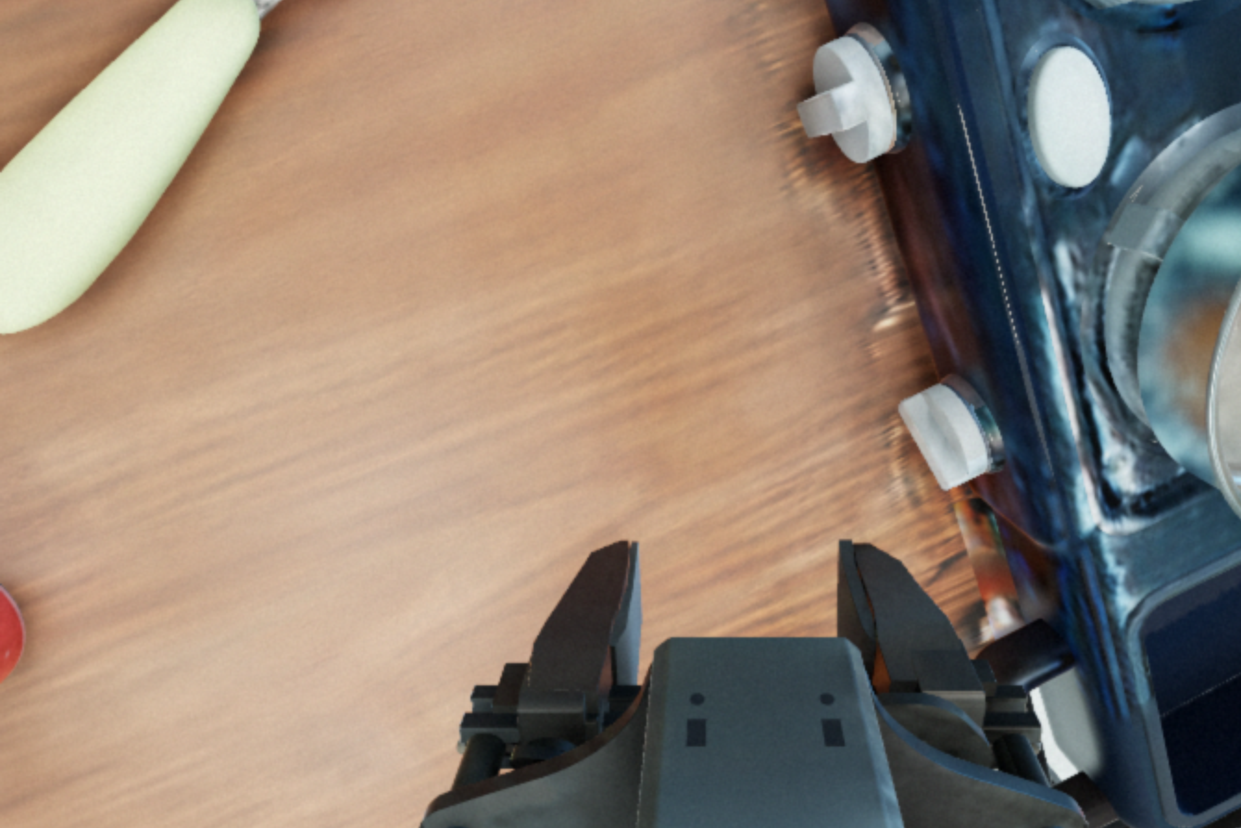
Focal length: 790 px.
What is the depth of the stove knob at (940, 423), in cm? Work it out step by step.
Real span ≈ 2.7 cm
Endpoints: (922, 391), (970, 477)
Span in pixels = √((970 − 922)² + (477 − 391)²) = 98 px
Depth = focal length × real span ÷ span in pixels = 790 × 2.7 ÷ 98 = 21.8 cm
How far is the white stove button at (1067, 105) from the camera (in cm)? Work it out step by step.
Real span ≈ 2.9 cm
Endpoints: (1067, 46), (1067, 187)
Span in pixels = 187 − 46 = 141 px
Depth = focal length × real span ÷ span in pixels = 790 × 2.9 ÷ 141 = 16.2 cm
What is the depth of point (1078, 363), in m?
0.196
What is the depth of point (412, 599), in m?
0.222
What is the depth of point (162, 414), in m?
0.192
